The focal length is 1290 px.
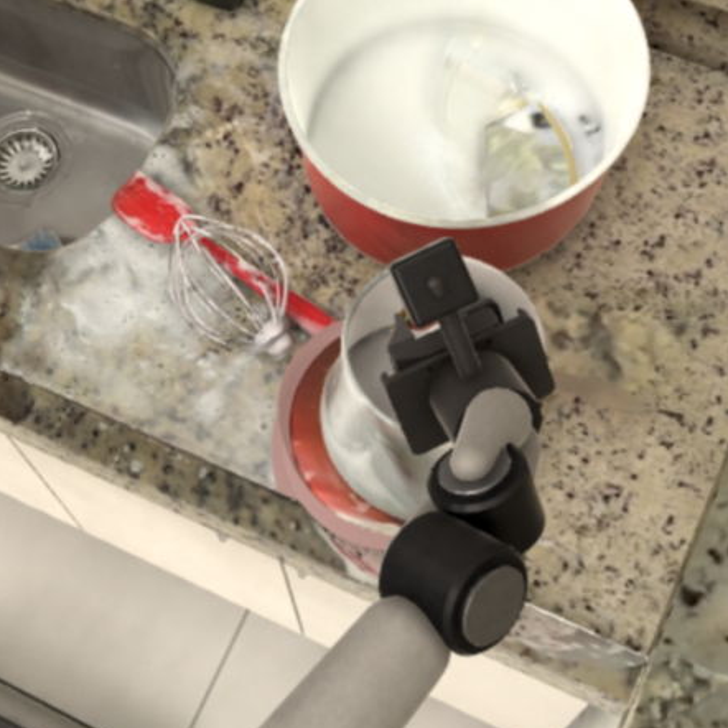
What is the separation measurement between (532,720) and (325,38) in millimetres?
847

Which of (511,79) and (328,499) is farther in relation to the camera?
(511,79)

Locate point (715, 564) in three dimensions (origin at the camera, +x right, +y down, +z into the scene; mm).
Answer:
(276, 158, 1041)

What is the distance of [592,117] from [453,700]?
2.694ft

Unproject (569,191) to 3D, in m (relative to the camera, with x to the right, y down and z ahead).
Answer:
(0.161, -0.136, 1.043)

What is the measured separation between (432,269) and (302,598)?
2.782 ft

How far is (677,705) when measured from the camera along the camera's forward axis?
3.275 ft

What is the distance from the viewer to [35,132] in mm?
1463

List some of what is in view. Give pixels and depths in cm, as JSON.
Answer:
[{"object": "pink tub", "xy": [358, 513], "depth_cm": 98.9}, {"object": "wire whisk", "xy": [267, 338], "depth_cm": 110.3}]

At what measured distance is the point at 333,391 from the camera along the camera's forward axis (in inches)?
38.84

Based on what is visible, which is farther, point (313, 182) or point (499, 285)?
point (313, 182)

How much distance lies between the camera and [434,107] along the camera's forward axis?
1234 millimetres

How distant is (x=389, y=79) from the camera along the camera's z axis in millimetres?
1247

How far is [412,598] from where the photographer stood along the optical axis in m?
0.690

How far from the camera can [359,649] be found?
0.673m

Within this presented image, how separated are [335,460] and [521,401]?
258 mm

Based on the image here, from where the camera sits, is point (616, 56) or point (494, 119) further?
point (494, 119)

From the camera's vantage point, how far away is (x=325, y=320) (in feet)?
3.740
